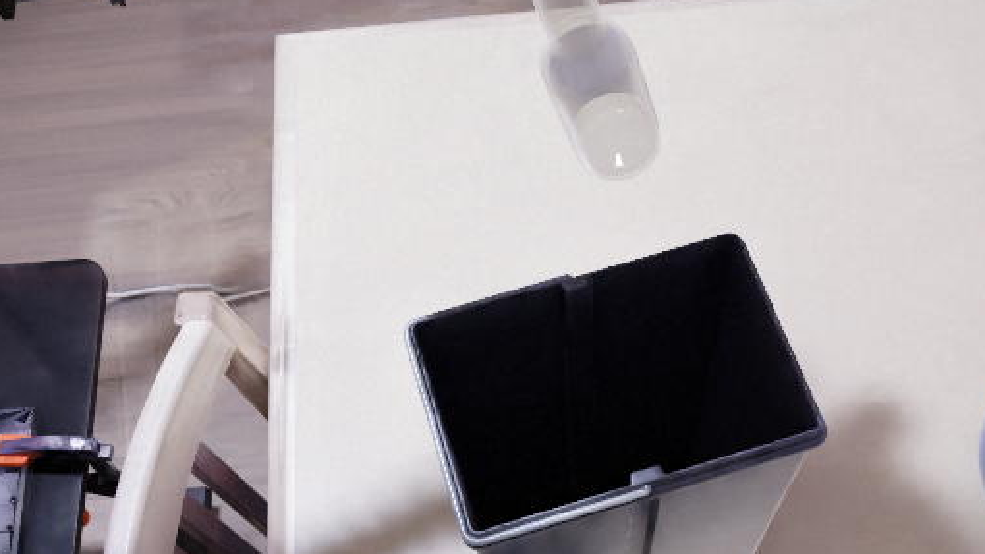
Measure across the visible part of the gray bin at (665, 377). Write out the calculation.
Physical size ≈ 22.1 cm
Edges: (448, 492), (808, 387)
Apparent size = √((808 - 448)² + (492 - 387)²) = 375 px
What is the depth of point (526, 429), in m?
1.030
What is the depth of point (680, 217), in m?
1.298
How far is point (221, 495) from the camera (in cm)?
124.1
